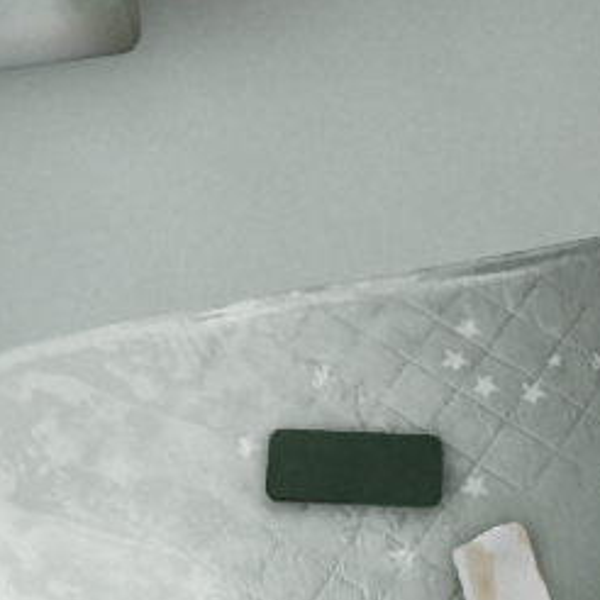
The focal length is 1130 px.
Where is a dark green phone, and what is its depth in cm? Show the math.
Location: (374, 476)
Edges: (268, 465), (441, 471)
Apparent span = √((441 − 268)² + (471 − 465)²) = 173 px
Physical span ≈ 15.6 cm
Distance = focal length × physical span / apparent span = 1130 × 15.6 / 173 = 101.9 cm
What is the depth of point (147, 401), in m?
1.048
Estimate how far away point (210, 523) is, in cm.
100.7
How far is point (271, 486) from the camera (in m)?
1.010
